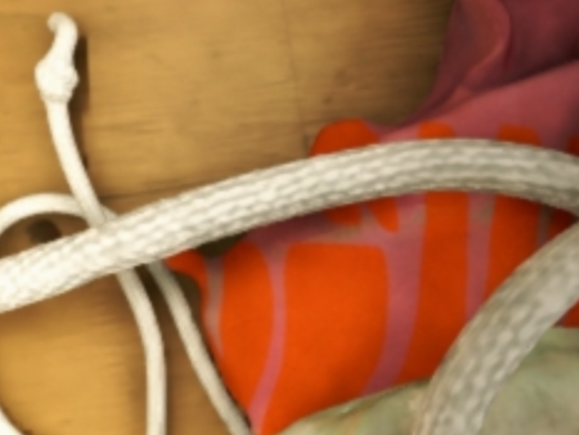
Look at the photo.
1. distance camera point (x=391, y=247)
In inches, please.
roughly 9.5 inches
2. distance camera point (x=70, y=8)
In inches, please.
roughly 10.6 inches
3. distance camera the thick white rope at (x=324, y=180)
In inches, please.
roughly 8.7 inches
